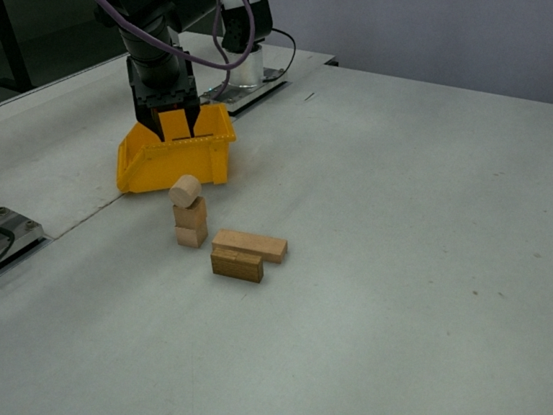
The camera's distance to the flat dark brown wooden brick seen at [219, 260] comes out to 565 millimeters.
Seen from the camera, of the tilted pale wooden cylinder seen at [189, 191] and the point at [372, 352] the further one is the tilted pale wooden cylinder seen at [189, 191].
Between the wood cube seen at [182, 233] and the point at [141, 362], the greater distance from the camera belongs to the wood cube seen at [182, 233].
By my estimate, the point at [410, 336] is 497 millimeters from the camera.
A string stretched from the wood cube seen at [182, 233] to the tilted pale wooden cylinder seen at [189, 191] would measure 66 millimeters.
The point at [141, 362] and the flat dark brown wooden brick seen at [219, 260] sit about 140 millimeters from each other.
